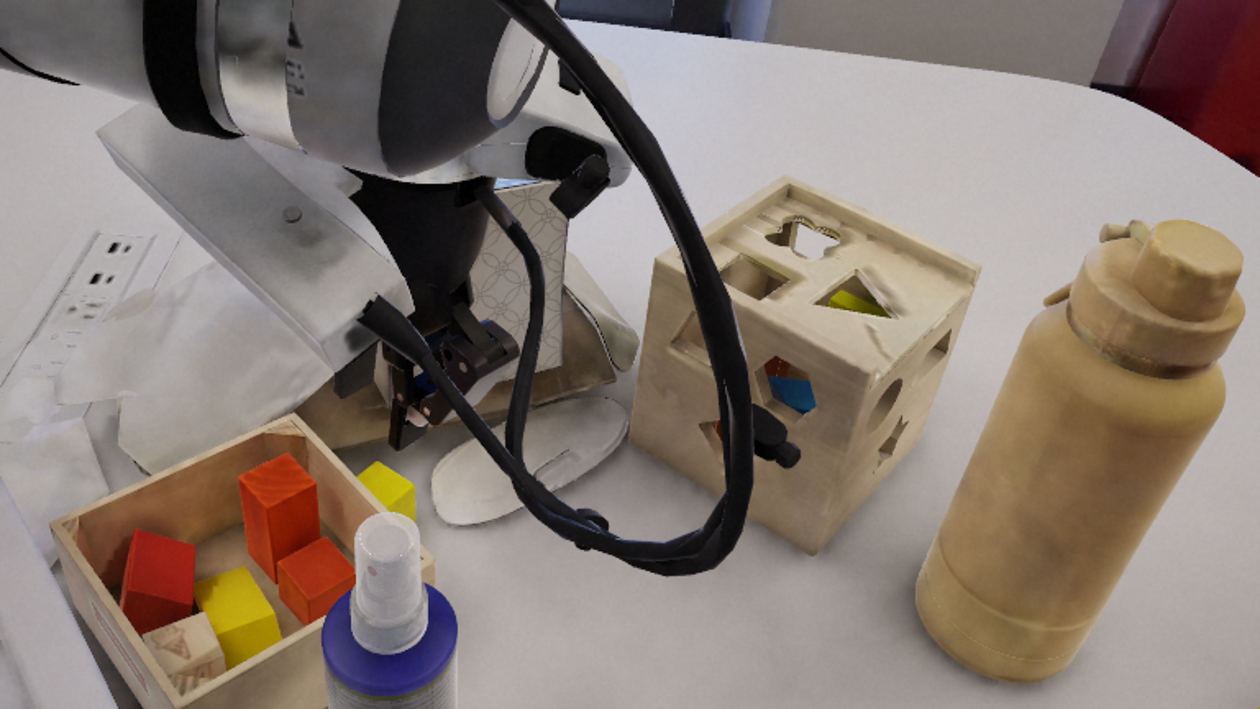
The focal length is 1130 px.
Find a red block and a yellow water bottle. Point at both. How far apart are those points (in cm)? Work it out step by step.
Red block: pixel (287, 488), depth: about 57.1 cm
Yellow water bottle: pixel (1050, 484), depth: about 52.2 cm
Offset across the image: about 36.7 cm
Depth offset = 57.1 - 52.2 = 4.9 cm
Straight-line distance = sqrt(offset across the image^2 + depth offset^2) = sqrt(36.7^2 + 4.9^2) = 37.0 cm
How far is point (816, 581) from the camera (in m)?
0.645
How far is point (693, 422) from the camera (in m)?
0.668
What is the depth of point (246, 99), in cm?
29.7
